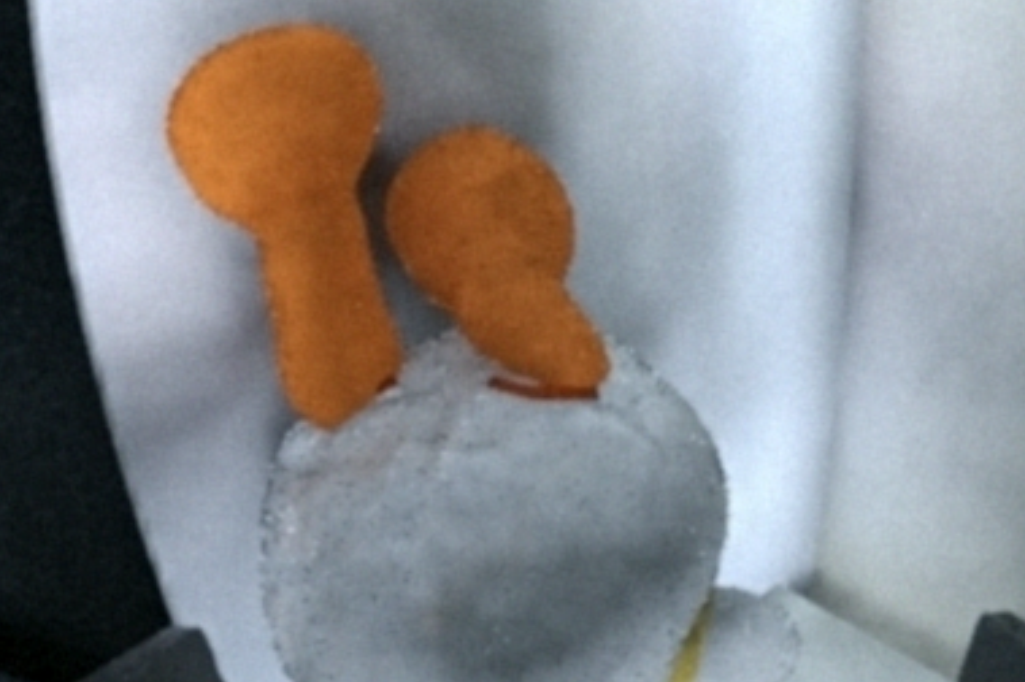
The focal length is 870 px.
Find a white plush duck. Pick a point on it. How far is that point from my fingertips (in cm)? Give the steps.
Where the fingertips would meet: pixel (589, 672), depth ≈ 9.8 cm
White plush duck: pixel (469, 577), depth ≈ 10.6 cm
Ahead = object depth − fingertip depth = 10.6 − 9.8 = 0.8 cm
Right of the fingertips ≈ -1.5 cm
Down from the fingertips ≈ -1.0 cm
Straight-line distance = √(ahead² + right² + down²) = √(0.8² + (-1.5)² + (-1.0)²) = 2.0 cm
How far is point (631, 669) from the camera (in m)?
0.12
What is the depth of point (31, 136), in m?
0.17
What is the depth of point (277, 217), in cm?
11.6
